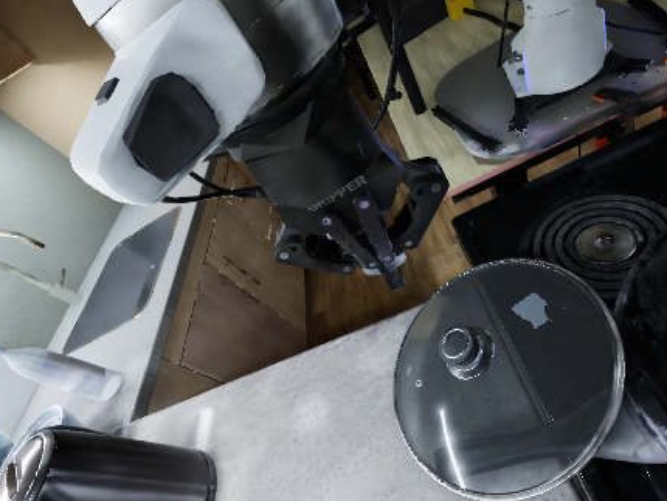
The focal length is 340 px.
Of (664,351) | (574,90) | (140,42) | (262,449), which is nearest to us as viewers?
(140,42)

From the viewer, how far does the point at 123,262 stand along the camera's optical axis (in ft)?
4.90

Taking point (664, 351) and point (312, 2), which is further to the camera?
point (664, 351)

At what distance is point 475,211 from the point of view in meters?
0.51

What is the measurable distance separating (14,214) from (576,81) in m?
1.83

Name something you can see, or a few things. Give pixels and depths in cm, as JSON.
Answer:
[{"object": "water bottle", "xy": [44, 369], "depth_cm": 74.6}]

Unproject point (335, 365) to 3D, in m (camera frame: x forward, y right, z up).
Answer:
(0.548, 0.006, -0.191)

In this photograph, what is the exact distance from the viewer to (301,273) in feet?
6.24

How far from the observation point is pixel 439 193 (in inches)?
8.07

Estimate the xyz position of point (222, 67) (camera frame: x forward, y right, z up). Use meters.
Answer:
(0.119, -0.037, 0.061)

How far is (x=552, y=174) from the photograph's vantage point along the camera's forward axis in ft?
1.56

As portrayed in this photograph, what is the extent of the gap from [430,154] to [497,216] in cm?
37.2

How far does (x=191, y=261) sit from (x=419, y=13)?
45.85 inches

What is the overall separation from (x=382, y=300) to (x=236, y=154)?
5.119 feet

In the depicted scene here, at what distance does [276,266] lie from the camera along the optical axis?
1694 mm

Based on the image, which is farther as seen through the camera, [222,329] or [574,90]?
[222,329]

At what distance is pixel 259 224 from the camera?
173.5cm

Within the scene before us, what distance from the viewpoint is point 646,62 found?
61.4 cm
